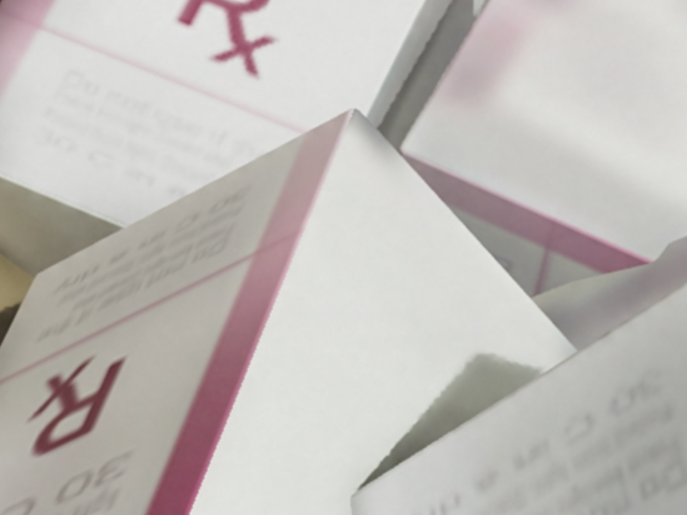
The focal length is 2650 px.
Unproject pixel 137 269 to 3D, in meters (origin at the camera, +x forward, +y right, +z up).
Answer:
(0.428, -0.033, -0.002)

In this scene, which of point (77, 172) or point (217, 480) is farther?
point (77, 172)

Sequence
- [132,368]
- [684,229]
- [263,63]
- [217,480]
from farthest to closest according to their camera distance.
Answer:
[263,63] > [684,229] > [132,368] > [217,480]

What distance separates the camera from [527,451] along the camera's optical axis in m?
0.353

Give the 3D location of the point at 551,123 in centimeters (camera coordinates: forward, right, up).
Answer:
(47.7, 3.7, 2.4)

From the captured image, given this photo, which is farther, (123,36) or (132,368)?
(123,36)

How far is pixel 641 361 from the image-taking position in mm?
340

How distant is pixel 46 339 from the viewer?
0.433 metres

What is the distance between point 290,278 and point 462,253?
0.046 metres

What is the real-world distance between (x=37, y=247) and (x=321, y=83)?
6.5 cm

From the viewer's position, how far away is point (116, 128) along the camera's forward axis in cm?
49.2

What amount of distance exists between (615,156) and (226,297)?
0.106m

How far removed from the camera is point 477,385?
0.413 meters

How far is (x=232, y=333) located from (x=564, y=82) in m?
0.121

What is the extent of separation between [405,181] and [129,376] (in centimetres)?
5.6

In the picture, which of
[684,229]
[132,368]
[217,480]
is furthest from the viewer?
[684,229]

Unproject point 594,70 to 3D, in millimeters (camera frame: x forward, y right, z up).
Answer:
(484, 46, 34)

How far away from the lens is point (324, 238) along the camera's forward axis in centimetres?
39.7

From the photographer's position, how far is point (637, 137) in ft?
1.564

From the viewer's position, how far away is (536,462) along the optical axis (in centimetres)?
35.1

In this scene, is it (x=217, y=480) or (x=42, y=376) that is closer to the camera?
(x=217, y=480)

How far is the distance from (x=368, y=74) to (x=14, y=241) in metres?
0.078

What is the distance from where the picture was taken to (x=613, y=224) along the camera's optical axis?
46.6 centimetres
